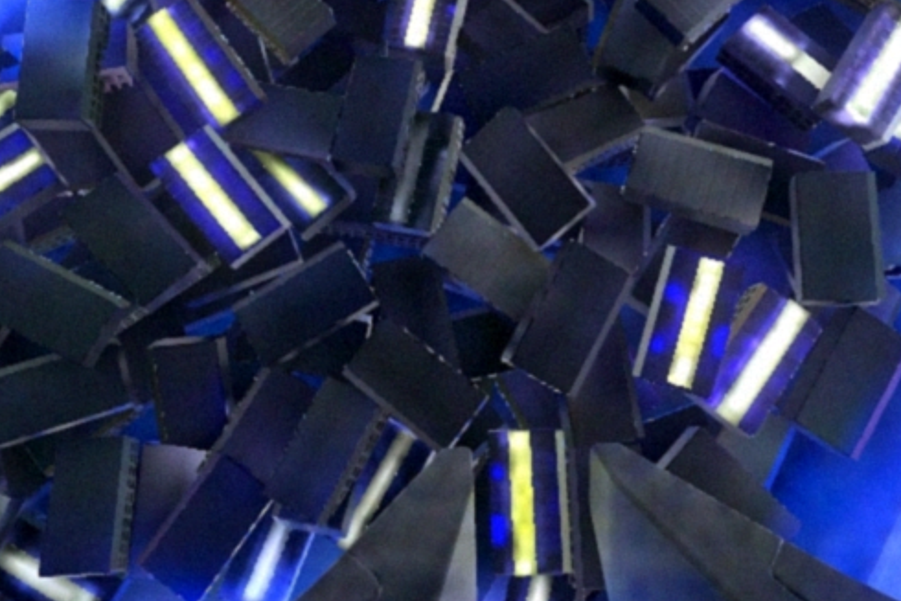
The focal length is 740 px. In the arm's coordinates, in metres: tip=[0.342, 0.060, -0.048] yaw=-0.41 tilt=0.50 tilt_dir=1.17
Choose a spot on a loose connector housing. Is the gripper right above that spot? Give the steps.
Loose connector housing: at (515, 500)
Where the gripper would land: (526, 478)
Gap right in the image ≈ -0.002 m
Gap up in the image ≈ -0.003 m
Image right, in the arm's axes = (cos(yaw), sin(yaw)) = (cos(-0.41), sin(-0.41)) = (0.917, -0.399)
Image up, in the arm's axes = (-sin(yaw), cos(yaw)) = (0.399, 0.917)
Move = gap right · image right + gap up · image up = -0.002 · (0.917, -0.399) + (-0.003) · (0.399, 0.917) = (-0.003, -0.002) m
New position = tip + move = (0.342, 0.060) + (-0.003, -0.002) = (0.339, 0.058) m
Distance to move = √((-0.003)² + (-0.002)²) = 0.004 m
Lined up (within 0.02 m)? 0.004 < 0.02, so yes
